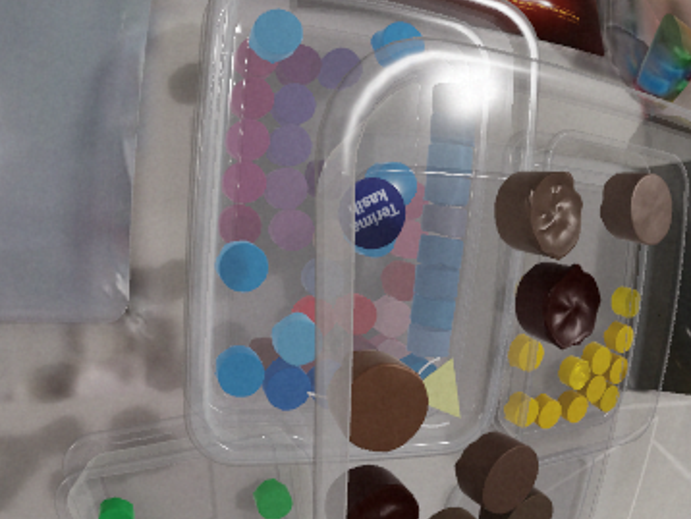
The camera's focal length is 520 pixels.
Query: Based on this photo, what's the distance between point (381, 423) and point (85, 72), in m? No need to be exact. Just the number.
Result: 0.18
Query: Distance, point (635, 218) to point (47, 128), in m? No need to be exact. Just the number.
Result: 0.21
Query: From where the camera sits, does point (589, 14) lie nearer than point (47, 128)?
Result: no
Query: Would point (635, 218) be farther from the viewpoint than point (8, 81)?
Result: no
Query: Now find how far point (8, 81) is from point (589, 14). Report lengths in m. No need to be exact. Just the number.
Result: 0.29
Query: Check whether point (87, 155) lies at a greater depth than point (381, 423).
Result: yes
Query: what depth is point (85, 72) at
Report lengths in m. No need to be exact. Just the number.
Result: 0.19
